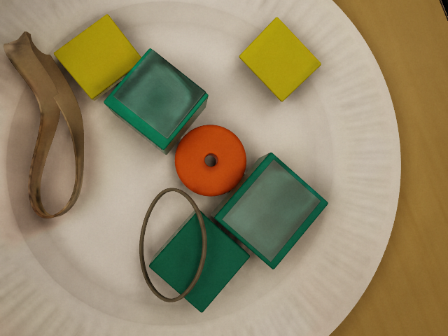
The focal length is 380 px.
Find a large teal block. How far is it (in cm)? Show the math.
Position in the image: (257, 213)
Opposite edges: (241, 242), (299, 176)
Span in pixels = √((299 - 241)² + (242 - 176)²) = 88 px
Actual span ≈ 4.0 cm
Depth = focal length · actual span / span in pixels = 380 · 4.0 / 88 = 17.3 cm
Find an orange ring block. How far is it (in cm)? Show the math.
Position in the image: (218, 137)
Opposite edges: (174, 160), (246, 160)
Span in pixels = 246 - 174 = 72 px
Actual span ≈ 3.6 cm
Depth = focal length · actual span / span in pixels = 380 · 3.6 / 72 = 19.0 cm
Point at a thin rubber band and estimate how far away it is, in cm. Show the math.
Position in the image: (183, 294)
Opposite edges: (173, 187), (173, 302)
Span in pixels = 302 - 187 = 115 px
Actual span ≈ 5.2 cm
Depth = focal length · actual span / span in pixels = 380 · 5.2 / 115 = 17.2 cm
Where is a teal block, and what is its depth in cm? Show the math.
Position in the image: (159, 86)
Opposite edges: (126, 75), (189, 127)
Span in pixels = √((189 - 126)² + (127 - 75)²) = 82 px
Actual span ≈ 3.8 cm
Depth = focal length · actual span / span in pixels = 380 · 3.8 / 82 = 17.6 cm
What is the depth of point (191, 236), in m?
0.168
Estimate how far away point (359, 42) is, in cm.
19.2
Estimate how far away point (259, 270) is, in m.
0.196
